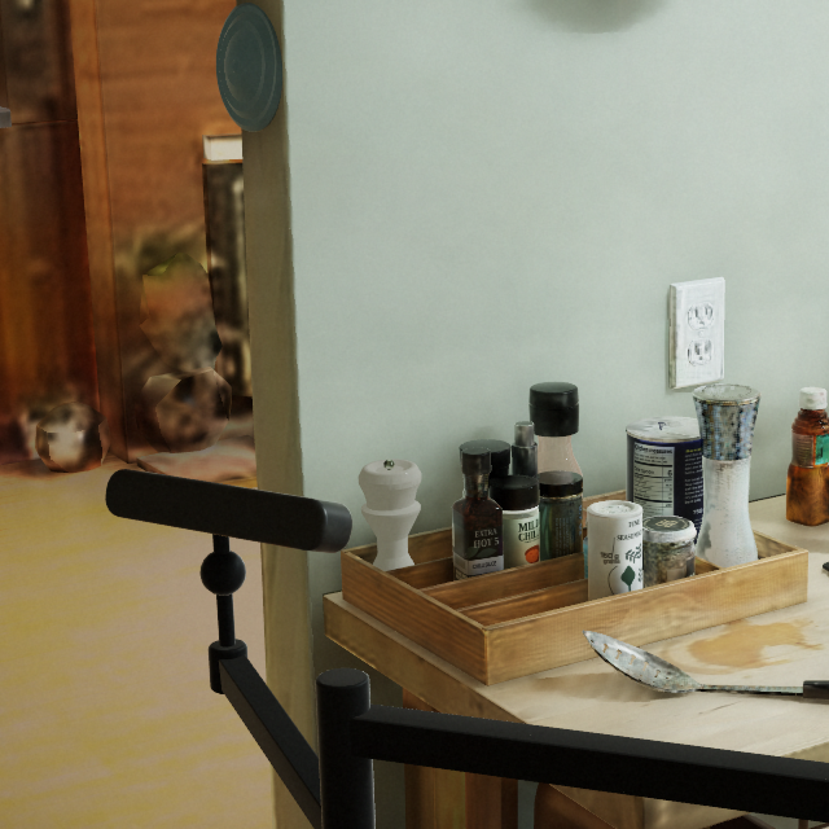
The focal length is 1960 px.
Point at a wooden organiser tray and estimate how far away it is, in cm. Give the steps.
Pixel: (488, 627)
Endpoints: (352, 605), (778, 608)
Span in pixels = √((778 - 352)² + (608 - 605)²) = 426 px
Physical span ≈ 40.1 cm
Distance = focal length · physical span / span in pixels = 1960 · 40.1 / 426 = 184.5 cm
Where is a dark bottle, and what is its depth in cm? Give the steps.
Pixel: (481, 542)
Endpoints: (452, 527), (502, 526)
Span in pixels = √((502 - 452)² + (527 - 526)²) = 50 px
Physical span ≈ 4.8 cm
Distance = focal length · physical span / span in pixels = 1960 · 4.8 / 50 = 188.2 cm
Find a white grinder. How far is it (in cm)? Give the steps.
Pixel: (395, 498)
Endpoints: (362, 514), (418, 514)
Span in pixels = 418 - 362 = 56 px
Physical span ≈ 5.3 cm
Distance = focal length · physical span / span in pixels = 1960 · 5.3 / 56 = 185.5 cm
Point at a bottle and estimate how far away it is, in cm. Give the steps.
Pixel: (814, 441)
Endpoints: (809, 526), (813, 409)
Span in pixels = √((813 - 809)² + (526 - 409)²) = 117 px
Physical span ≈ 12.6 cm
Distance = focal length · physical span / span in pixels = 1960 · 12.6 / 117 = 211.1 cm
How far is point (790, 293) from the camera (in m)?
2.155
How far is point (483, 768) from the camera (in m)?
0.977
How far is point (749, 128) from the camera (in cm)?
207.8
